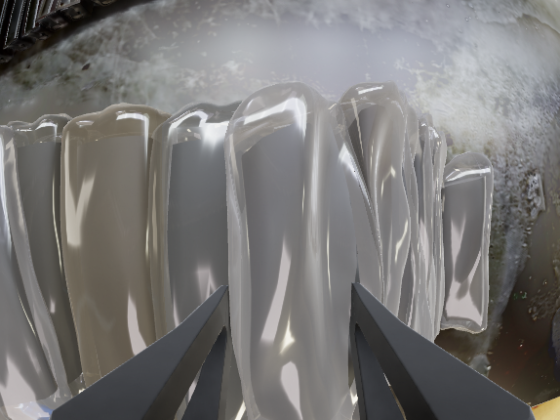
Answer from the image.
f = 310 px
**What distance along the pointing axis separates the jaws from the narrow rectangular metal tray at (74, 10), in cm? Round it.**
About 23 centimetres, forward only.

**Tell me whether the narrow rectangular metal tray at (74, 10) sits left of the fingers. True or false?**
True

